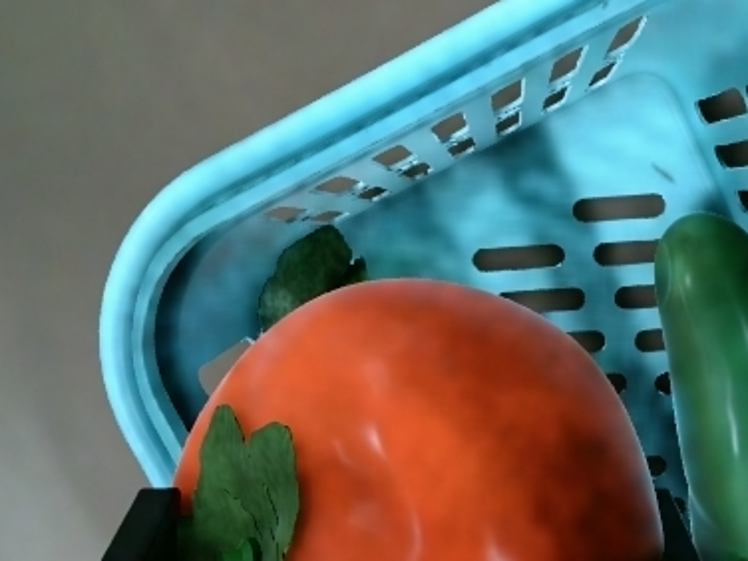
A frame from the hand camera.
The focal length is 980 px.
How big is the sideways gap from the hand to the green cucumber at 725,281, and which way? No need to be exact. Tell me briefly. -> 4 inches to the right.
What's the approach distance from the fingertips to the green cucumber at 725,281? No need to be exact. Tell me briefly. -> Roughly 6 inches.
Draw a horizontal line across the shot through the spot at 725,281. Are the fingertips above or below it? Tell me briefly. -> In the shot, the fingertips are below the spot at 725,281.
